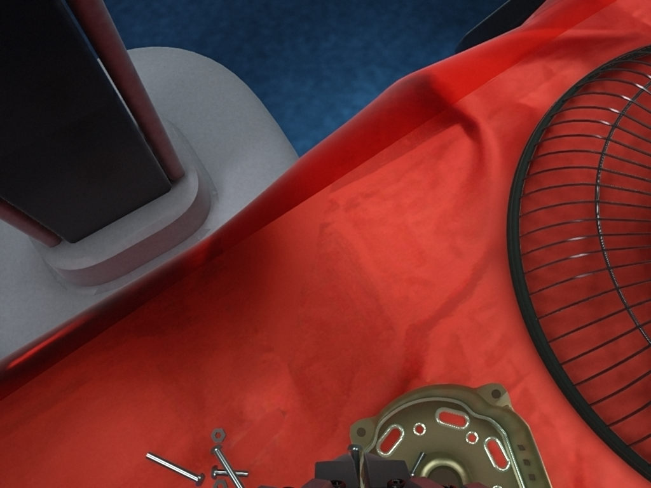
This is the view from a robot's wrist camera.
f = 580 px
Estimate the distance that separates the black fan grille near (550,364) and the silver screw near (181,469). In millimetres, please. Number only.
177
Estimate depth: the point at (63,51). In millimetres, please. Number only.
442
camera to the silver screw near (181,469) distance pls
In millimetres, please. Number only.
261
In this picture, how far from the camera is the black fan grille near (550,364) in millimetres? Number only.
271
